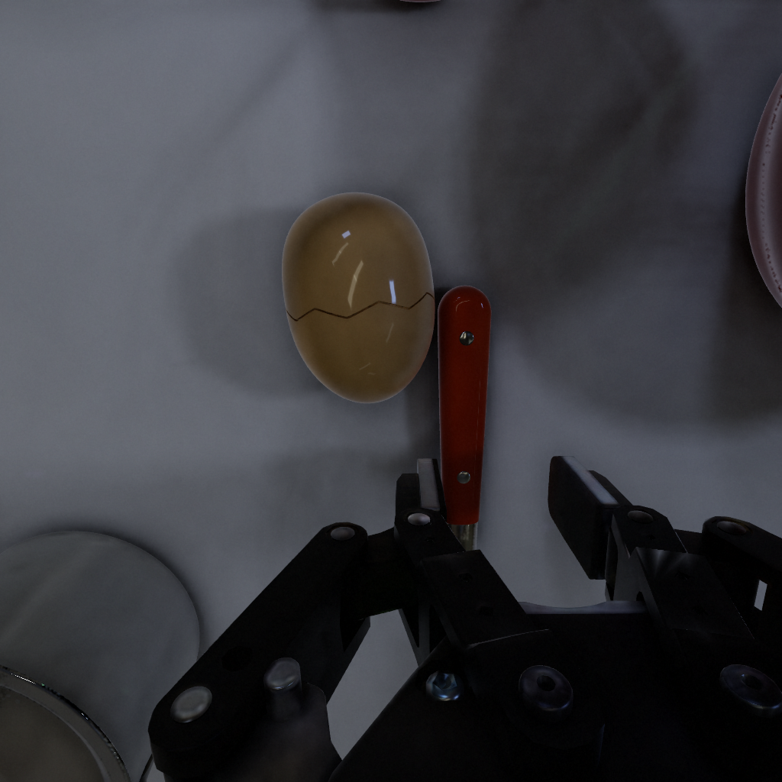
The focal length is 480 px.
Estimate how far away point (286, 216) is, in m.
0.162
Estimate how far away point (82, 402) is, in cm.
17.7
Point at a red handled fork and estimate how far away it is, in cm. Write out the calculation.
Pixel: (462, 334)
Edges: (439, 418), (485, 418)
Apparent size = 485 − 439 = 46 px
True size ≈ 1.6 cm
Depth = focal length × true size / apparent size = 480 × 1.6 / 46 = 16.7 cm
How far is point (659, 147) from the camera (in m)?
0.159
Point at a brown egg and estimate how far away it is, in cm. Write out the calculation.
Pixel: (347, 263)
Edges: (281, 264), (425, 243)
Apparent size = √((425 − 281)² + (264 − 243)²) = 146 px
True size ≈ 4.0 cm
Depth = focal length × true size / apparent size = 480 × 4.0 / 146 = 13.2 cm
